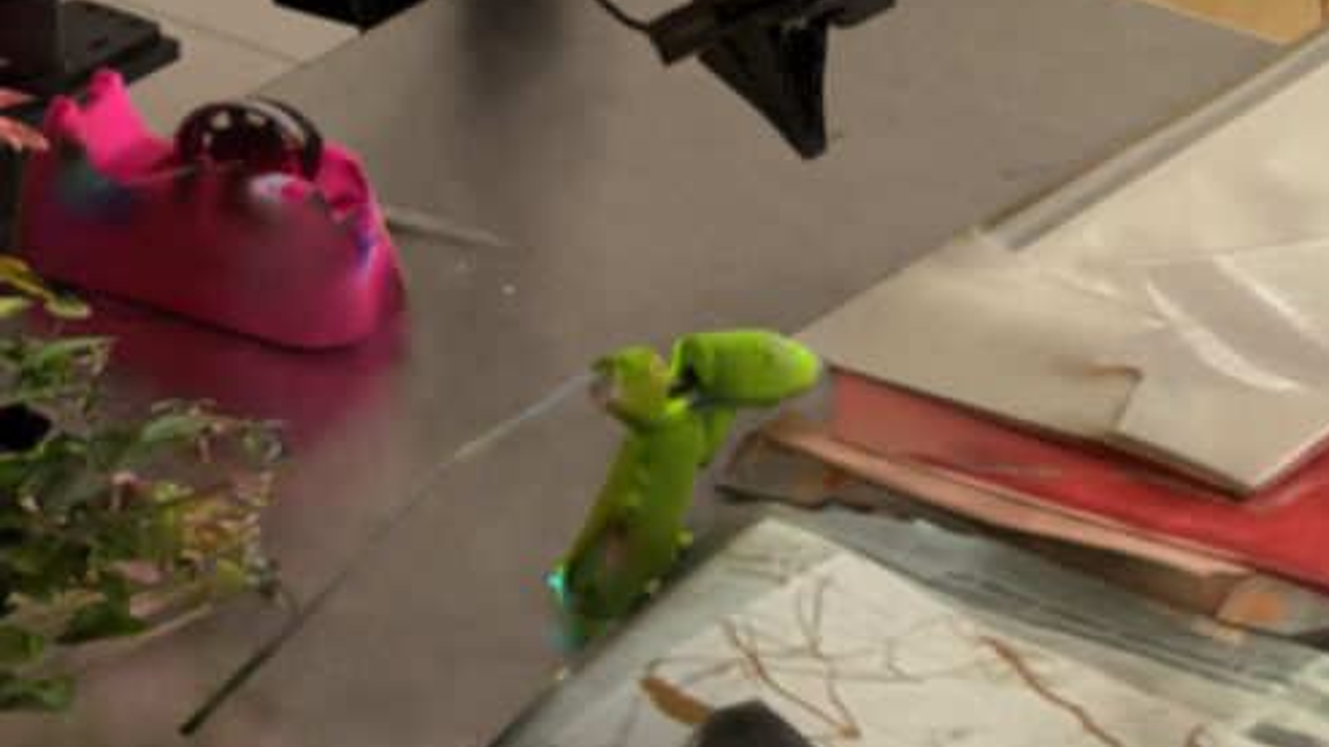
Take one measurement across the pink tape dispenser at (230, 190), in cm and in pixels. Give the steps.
True span ≈ 13.2 cm
Edge pixels: (192, 322), (257, 98)
Span in pixels = √((257 − 192)² + (322 − 98)²) = 233 px
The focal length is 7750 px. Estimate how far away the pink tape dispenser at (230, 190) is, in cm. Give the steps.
Distance from the camera = focal length × true span ÷ span in pixels = 7750 × 13.2 ÷ 233 = 439.1 cm
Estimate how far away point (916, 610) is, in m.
3.99
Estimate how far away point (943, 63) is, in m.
4.60
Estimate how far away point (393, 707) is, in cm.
390.3
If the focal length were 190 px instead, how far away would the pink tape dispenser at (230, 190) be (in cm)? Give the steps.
Distance from the camera = focal length × true span ÷ span in pixels = 190 × 13.2 ÷ 233 = 10.8 cm
